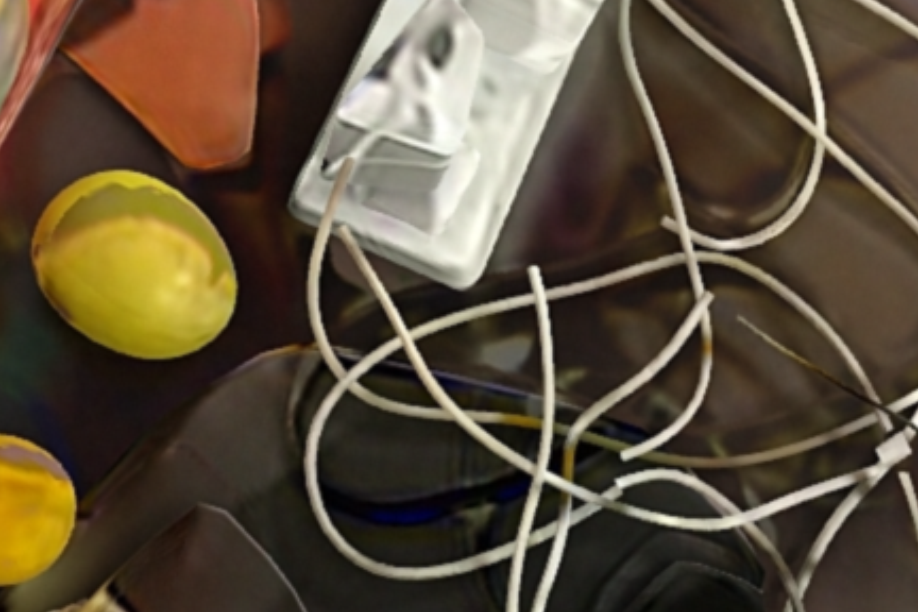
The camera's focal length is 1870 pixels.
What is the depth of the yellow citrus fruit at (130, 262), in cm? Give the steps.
Actual span ≈ 8.0 cm
Edges: (61, 193), (210, 341)
Span in pixels = √((210 − 61)² + (341 − 193)²) = 210 px
Depth = focal length × actual span / span in pixels = 1870 × 8.0 / 210 = 71.2 cm
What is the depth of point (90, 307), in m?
0.695
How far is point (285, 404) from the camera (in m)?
0.734
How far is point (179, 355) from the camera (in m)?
0.715
